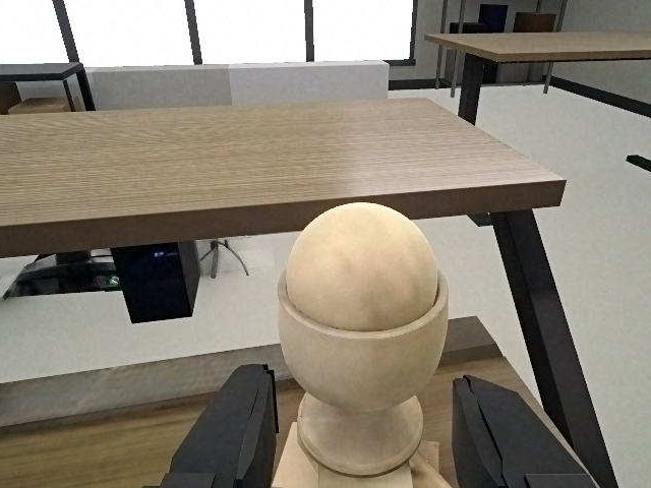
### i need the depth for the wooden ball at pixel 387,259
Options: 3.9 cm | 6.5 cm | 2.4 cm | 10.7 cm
10.7 cm

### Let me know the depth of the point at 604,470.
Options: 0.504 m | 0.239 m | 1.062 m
0.239 m

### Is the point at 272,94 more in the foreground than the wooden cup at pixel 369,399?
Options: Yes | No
No

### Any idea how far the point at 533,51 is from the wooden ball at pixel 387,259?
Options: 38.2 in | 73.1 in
73.1 in

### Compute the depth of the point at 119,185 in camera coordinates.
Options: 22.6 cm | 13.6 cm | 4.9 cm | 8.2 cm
22.6 cm

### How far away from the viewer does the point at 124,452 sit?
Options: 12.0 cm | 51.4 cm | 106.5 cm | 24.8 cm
24.8 cm

